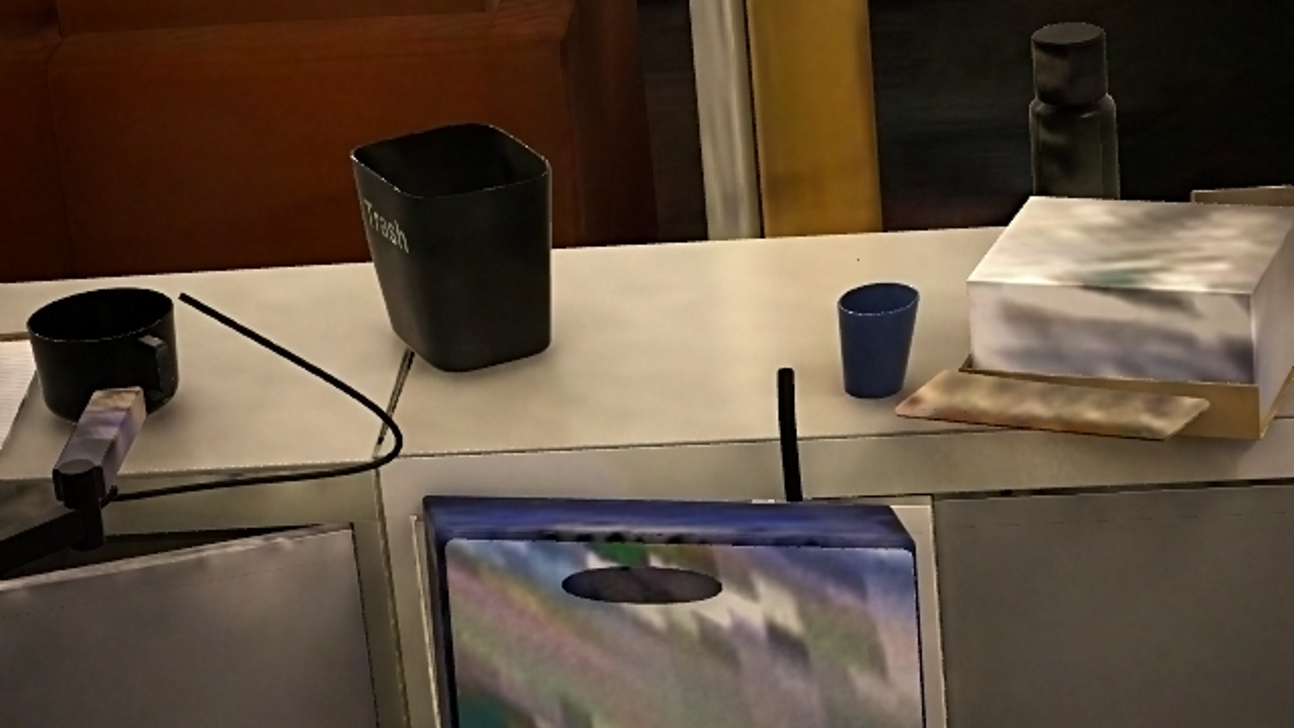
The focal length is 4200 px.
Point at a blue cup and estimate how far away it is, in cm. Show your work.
Pixel: (878, 342)
Edge pixels: (878, 283), (878, 398)
Apparent span = 398 - 283 = 115 px
Real span ≈ 10.2 cm
Depth = focal length · real span / apparent span = 4200 · 10.2 / 115 = 372.5 cm
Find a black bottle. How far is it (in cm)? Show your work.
Pixel: (1068, 120)
Edge pixels: (1029, 114), (1115, 110)
Apparent span = √((1115 - 1029)² + (114 - 110)²) = 86 px
Real span ≈ 7.6 cm
Depth = focal length · real span / apparent span = 4200 · 7.6 / 86 = 371.2 cm
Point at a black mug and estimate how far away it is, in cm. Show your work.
Pixel: (98, 356)
Edge pixels: (34, 362), (175, 346)
Apparent span = √((175 - 34)² + (362 - 346)²) = 142 px
Real span ≈ 12.1 cm
Depth = focal length · real span / apparent span = 4200 · 12.1 / 142 = 357.9 cm
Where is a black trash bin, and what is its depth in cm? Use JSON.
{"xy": [425, 195], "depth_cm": 376.7}
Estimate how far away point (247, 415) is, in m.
3.617
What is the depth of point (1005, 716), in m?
3.553
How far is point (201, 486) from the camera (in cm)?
308.3
